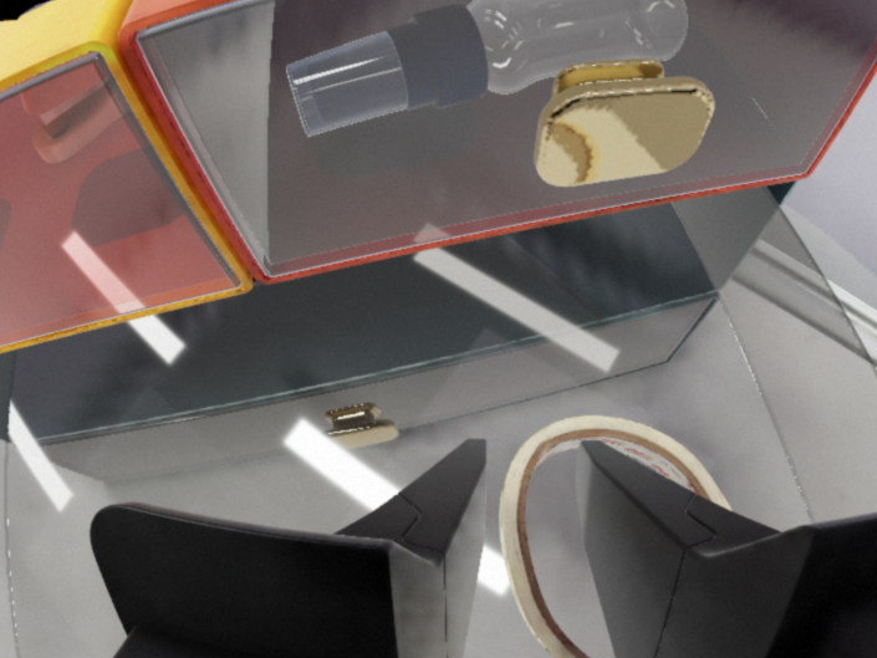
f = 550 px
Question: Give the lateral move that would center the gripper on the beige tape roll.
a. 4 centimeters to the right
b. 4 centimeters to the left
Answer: a. 4 centimeters to the right

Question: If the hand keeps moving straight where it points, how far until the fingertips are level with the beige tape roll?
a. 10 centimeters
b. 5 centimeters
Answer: b. 5 centimeters

